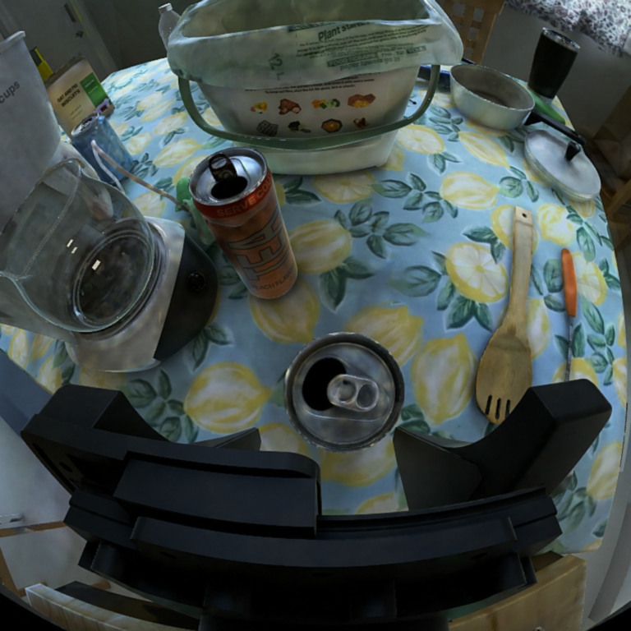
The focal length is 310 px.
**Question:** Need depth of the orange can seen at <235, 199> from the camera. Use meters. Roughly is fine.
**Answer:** 0.17 meters

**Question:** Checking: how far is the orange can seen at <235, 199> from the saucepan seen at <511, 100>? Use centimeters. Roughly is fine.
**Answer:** 59 centimeters

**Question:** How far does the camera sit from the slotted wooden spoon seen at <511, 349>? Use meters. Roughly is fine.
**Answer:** 0.27 meters

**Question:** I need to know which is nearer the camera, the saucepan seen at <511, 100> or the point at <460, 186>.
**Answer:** the point at <460, 186>

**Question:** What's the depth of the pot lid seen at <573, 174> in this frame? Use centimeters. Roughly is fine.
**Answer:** 33 centimeters

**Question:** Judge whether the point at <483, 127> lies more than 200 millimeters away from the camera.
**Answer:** yes

